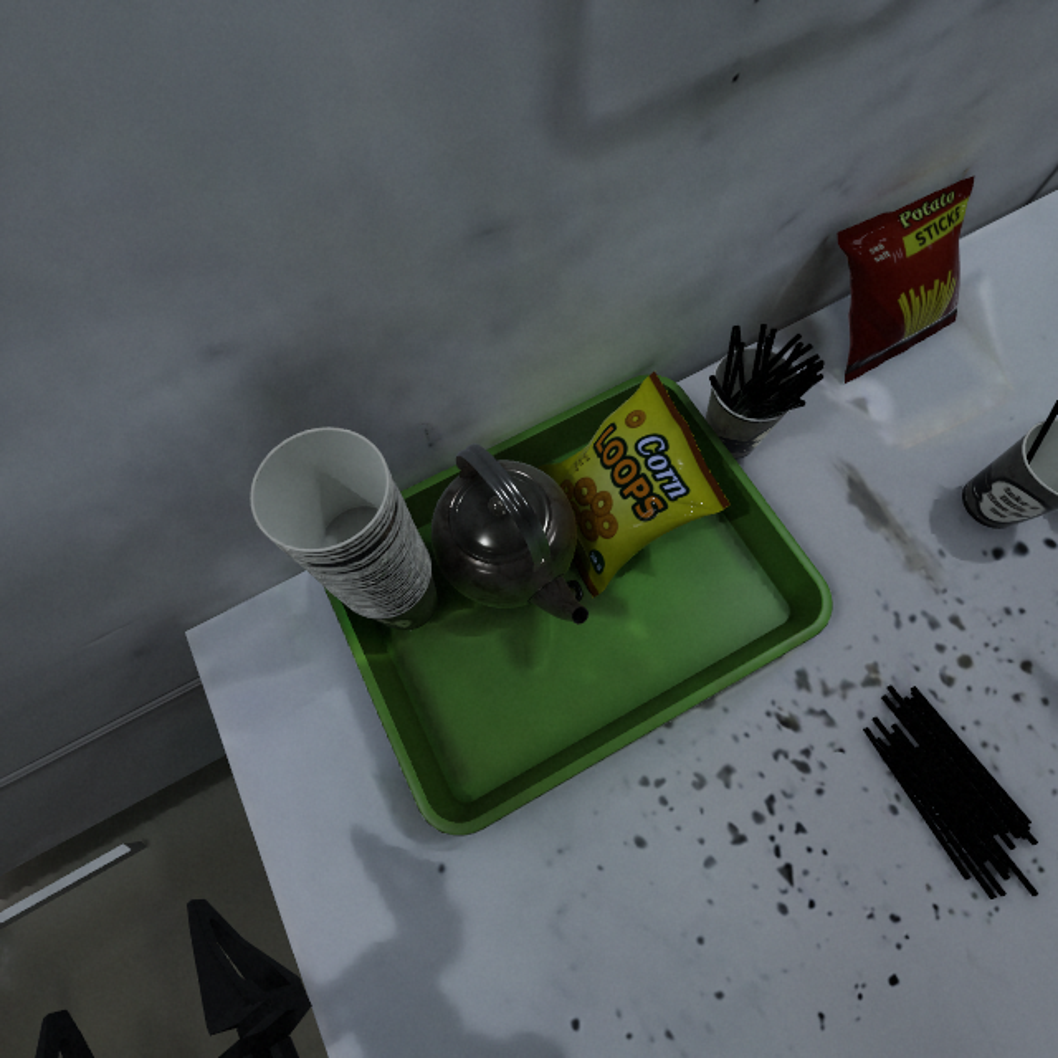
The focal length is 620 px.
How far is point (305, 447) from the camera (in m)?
0.35
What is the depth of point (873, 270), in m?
0.55
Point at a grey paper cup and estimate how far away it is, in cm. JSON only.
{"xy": [719, 417], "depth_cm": 53.7}
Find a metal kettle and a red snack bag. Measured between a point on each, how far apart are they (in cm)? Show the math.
Metal kettle: at (543, 571), depth ~ 48.2 cm
Red snack bag: at (916, 303), depth ~ 57.0 cm
Difference across the image ~ 41.7 cm
Depth difference = 57.0 - 48.2 = 8.8 cm
Total distance = sqrt(difference across the image**2 + depth difference**2) = sqrt(41.7**2 + 8.8**2) = 42.6 cm
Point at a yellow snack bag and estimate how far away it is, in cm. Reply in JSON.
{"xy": [647, 458], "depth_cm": 50.0}
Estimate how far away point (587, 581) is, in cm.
55.2
